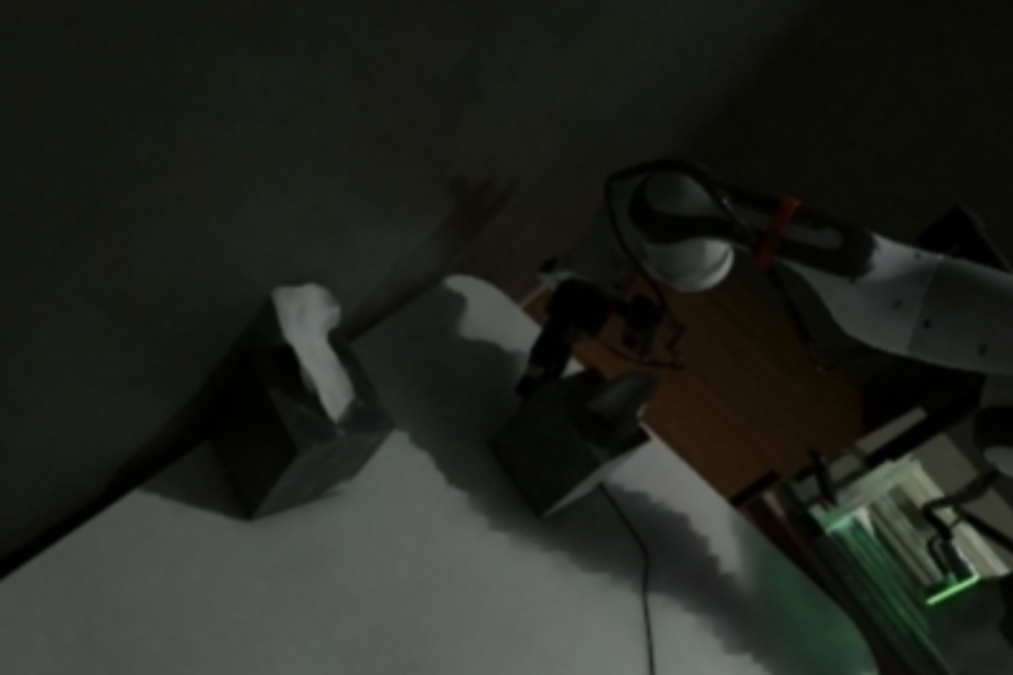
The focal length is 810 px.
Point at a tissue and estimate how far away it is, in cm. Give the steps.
Location: (311, 321)
Edge pixels: (301, 286), (340, 414)
Apparent size = √((340 − 301)² + (414 − 286)²) = 134 px
Real size ≈ 12.3 cm
Depth = focal length × real size ÷ apparent size = 810 × 12.3 ÷ 134 = 74.4 cm
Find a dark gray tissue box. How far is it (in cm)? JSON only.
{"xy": [250, 440], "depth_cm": 73.6}
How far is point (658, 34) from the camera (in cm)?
111.0
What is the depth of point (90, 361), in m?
0.511
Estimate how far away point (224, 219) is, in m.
0.508
